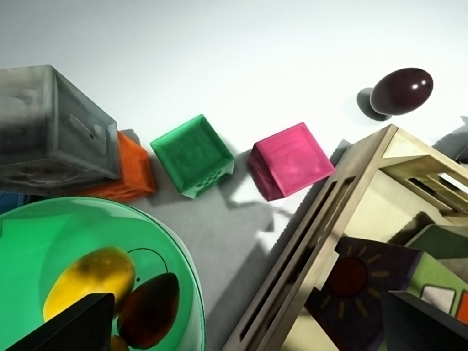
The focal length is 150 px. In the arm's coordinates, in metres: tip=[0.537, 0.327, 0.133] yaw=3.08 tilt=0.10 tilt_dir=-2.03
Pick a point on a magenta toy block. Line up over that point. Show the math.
Magenta toy block: pixel (295, 151)
Where the gripper would land: (233, 241)
Offset right in the picture ≈ 0.052 m
Offset up in the picture ≈ 0.084 m
Picture right, in the arm's axes = (cos(yaw), sin(yaw)) = (cos(3.08), sin(3.08)) = (-0.998, 0.062)
Picture up, in the arm's axes = (-sin(yaw), cos(yaw)) = (-0.062, -0.998)
Move = offset right × picture right + offset up × picture up = 0.052 × (-0.998, 0.062) + 0.084 × (-0.062, -0.998) = (-0.057, -0.081) m
New position = tip + move = (0.537, 0.327) + (-0.057, -0.081) = (0.480, 0.246) m
Distance to move = √((-0.057)² + (-0.081)²) = 0.099 m
Already lined up (within 0.02 m)? 0.099 ≥ 0.02, so no
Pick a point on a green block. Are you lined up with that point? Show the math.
Green block: pixel (194, 149)
Where the gripper would land: (233, 241)
Offset right in the picture ≈ -0.037 m
Offset up in the picture ≈ 0.085 m
Picture right, in the arm's axes = (cos(yaw), sin(yaw)) = (cos(3.08), sin(3.08)) = (-0.998, 0.062)
Picture up, in the arm's axes = (-sin(yaw), cos(yaw)) = (-0.062, -0.998)
Move = offset right × picture right + offset up × picture up = -0.037 × (-0.998, 0.062) + 0.085 × (-0.062, -0.998) = (0.032, -0.087) m
New position = tip + move = (0.537, 0.327) + (0.032, -0.087) = (0.569, 0.240) m
Distance to move = √(0.032² + (-0.087)²) = 0.093 m
Lined up (within 0.02 m)? 0.093 ≥ 0.02, so no
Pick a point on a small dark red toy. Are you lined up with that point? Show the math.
Small dark red toy: pixel (406, 85)
Where the gripper would land: (233, 241)
Offset right in the picture ≈ 0.187 m
Offset up in the picture ≈ 0.167 m
Picture right, in the arm's axes = (cos(yaw), sin(yaw)) = (cos(3.08), sin(3.08)) = (-0.998, 0.062)
Picture up, in the arm's axes = (-sin(yaw), cos(yaw)) = (-0.062, -0.998)
Move = offset right × picture right + offset up × picture up = 0.187 × (-0.998, 0.062) + 0.167 × (-0.062, -0.998) = (-0.197, -0.155) m
New position = tip + move = (0.537, 0.327) + (-0.197, -0.155) = (0.340, 0.172) m
Distance to move = √((-0.197)² + (-0.155)²) = 0.251 m
Lined up (within 0.02 m)? 0.251 ≥ 0.02, so no
